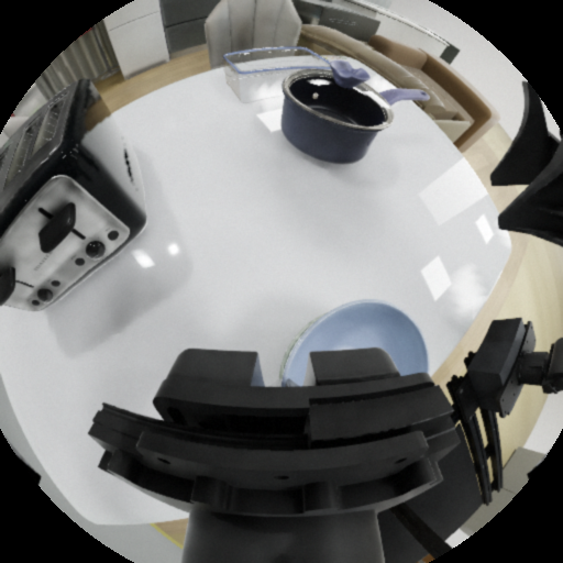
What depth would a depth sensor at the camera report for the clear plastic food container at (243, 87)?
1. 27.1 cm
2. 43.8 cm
1
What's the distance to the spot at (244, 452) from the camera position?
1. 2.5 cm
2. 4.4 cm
1
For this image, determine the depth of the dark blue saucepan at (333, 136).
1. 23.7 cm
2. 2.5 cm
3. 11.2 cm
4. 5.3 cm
1
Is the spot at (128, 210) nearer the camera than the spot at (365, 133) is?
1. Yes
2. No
1
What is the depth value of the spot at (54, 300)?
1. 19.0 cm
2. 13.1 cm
1
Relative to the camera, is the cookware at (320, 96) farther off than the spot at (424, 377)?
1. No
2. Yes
2
